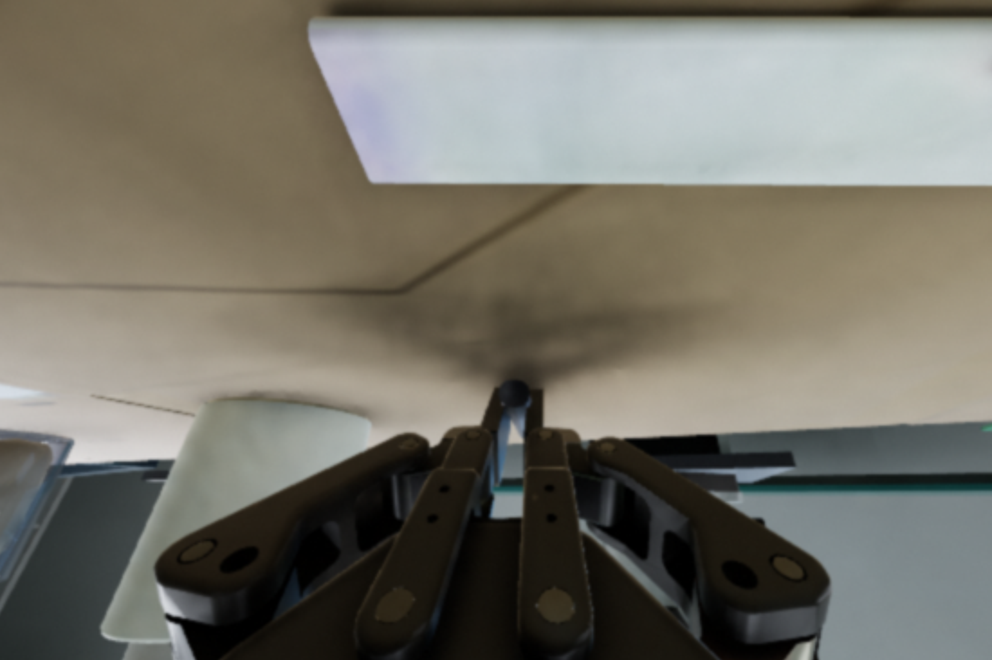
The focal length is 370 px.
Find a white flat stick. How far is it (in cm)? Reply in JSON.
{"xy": [899, 76], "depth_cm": 3.9}
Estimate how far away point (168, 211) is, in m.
0.065
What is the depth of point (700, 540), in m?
0.077
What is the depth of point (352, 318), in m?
0.101
